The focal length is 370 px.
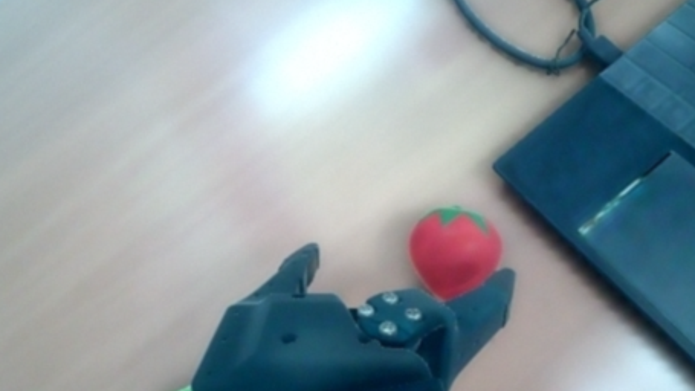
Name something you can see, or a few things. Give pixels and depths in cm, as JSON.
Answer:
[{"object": "black cable", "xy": [532, 60], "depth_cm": 25.8}]

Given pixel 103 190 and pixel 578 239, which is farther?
pixel 103 190

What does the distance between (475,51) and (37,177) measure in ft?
1.229

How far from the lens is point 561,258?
0.230 m

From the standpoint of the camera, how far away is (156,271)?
0.273 metres

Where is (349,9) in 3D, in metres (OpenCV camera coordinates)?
(0.001, -0.156, 0.304)

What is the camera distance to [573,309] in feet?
0.729

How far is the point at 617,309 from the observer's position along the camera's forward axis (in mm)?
218

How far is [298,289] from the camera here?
0.510ft

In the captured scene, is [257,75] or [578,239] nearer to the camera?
[578,239]

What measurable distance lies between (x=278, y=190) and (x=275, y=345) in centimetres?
18.3

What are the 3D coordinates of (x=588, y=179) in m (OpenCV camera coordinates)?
(0.146, -0.010, 0.222)

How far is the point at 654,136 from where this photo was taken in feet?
0.727

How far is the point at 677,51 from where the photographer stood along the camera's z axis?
0.231m

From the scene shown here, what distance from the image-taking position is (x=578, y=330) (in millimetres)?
219

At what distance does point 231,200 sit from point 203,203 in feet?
0.073

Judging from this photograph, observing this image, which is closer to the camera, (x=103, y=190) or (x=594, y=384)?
(x=594, y=384)

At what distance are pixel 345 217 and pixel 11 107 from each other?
33.3 centimetres
